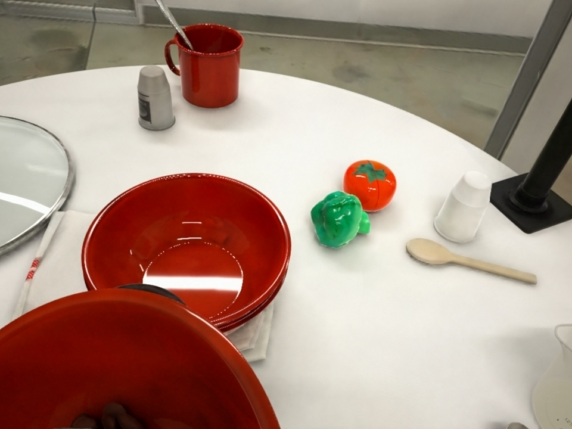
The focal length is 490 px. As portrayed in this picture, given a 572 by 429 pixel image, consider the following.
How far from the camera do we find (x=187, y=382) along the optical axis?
0.197 meters

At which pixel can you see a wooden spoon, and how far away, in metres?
(432, 252), 0.498 metres

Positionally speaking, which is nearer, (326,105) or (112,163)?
(112,163)

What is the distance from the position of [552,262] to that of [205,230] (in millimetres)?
357

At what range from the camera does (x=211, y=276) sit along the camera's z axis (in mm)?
429

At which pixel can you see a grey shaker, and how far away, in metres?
(155, 80), 0.568 metres

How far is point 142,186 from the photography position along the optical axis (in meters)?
0.427

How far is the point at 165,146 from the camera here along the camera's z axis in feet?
1.922

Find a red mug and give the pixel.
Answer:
(211, 57)

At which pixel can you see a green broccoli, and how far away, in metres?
[336,214], 0.463 metres

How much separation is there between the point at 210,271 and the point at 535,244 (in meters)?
0.347

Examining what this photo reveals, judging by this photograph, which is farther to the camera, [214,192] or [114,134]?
[114,134]

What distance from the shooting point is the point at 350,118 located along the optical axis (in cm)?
67.0

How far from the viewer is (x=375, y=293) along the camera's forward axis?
45.8cm

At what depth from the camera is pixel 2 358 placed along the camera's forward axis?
19.2cm

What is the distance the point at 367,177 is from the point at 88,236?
0.278 meters

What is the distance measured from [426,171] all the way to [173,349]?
475mm

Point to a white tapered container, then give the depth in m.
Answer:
(453, 223), 0.503 m

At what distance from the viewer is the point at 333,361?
40.3 centimetres

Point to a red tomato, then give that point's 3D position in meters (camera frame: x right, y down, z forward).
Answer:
(382, 188), at (0.100, -0.027, 0.508)

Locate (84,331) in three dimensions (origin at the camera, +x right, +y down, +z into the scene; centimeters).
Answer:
(-8.0, 4.7, 19.5)

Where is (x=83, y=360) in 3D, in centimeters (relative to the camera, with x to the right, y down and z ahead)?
(-8.4, 6.1, 20.3)

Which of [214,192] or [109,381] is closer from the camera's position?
[109,381]
